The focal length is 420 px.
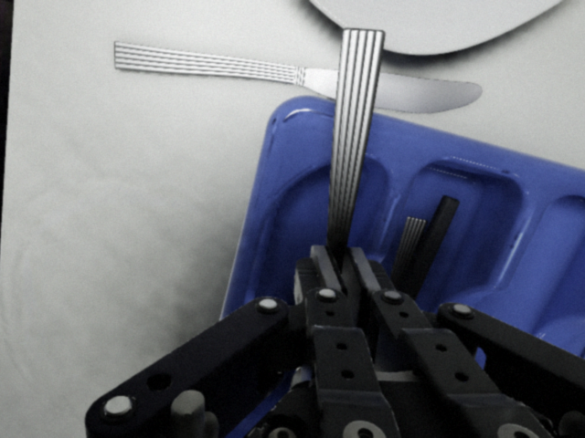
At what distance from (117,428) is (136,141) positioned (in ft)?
0.697

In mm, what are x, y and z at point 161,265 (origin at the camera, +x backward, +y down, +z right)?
(-281, 32, -90)

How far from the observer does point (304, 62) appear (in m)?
0.239

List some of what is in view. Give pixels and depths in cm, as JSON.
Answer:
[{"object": "ribbed spoon", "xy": [399, 270], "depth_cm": 27.0}, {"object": "ribbed fork", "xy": [368, 47], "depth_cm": 14.0}, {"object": "ribbed knife", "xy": [229, 67], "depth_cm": 23.7}]

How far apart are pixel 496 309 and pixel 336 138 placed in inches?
7.70

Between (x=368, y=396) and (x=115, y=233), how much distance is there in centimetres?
23.9

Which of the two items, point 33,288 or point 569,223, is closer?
point 569,223

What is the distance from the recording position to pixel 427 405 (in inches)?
3.32

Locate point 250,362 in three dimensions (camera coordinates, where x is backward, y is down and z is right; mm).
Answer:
(-103, 36, -10)

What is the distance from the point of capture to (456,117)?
0.246m

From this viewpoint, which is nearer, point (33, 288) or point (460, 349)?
point (460, 349)

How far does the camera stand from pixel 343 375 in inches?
3.41

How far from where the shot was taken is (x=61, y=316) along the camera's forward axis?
0.296 m

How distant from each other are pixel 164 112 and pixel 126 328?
0.520 feet

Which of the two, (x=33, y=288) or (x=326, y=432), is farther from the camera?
(x=33, y=288)

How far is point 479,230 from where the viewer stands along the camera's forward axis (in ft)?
0.806

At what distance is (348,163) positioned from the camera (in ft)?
0.503

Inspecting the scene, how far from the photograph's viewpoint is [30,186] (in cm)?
26.7
